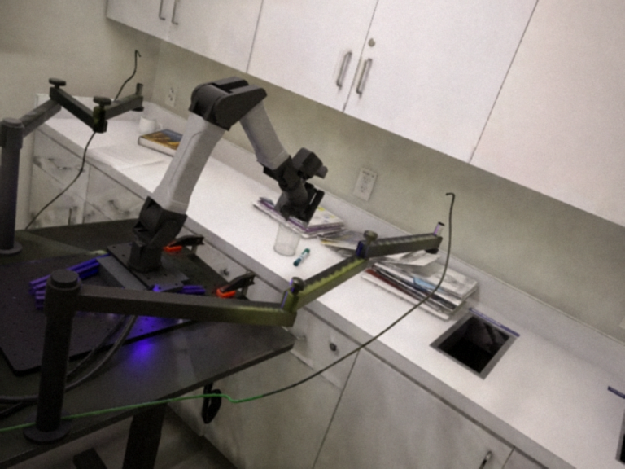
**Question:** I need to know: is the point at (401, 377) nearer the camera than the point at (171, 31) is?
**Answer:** yep

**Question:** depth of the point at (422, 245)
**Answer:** It's 1.0 meters away.

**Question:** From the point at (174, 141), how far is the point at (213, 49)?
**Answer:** Roughly 0.6 meters in a straight line.

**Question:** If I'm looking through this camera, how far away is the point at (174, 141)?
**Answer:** Estimated at 2.3 meters.

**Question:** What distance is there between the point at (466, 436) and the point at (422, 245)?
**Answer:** Looks like 0.5 meters.

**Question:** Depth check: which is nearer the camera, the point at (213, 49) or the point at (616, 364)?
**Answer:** The point at (616, 364) is in front.

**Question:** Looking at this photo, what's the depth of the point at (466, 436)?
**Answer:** 1.2 meters, roughly.

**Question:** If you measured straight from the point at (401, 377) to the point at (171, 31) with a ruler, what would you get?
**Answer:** It's about 1.6 meters.

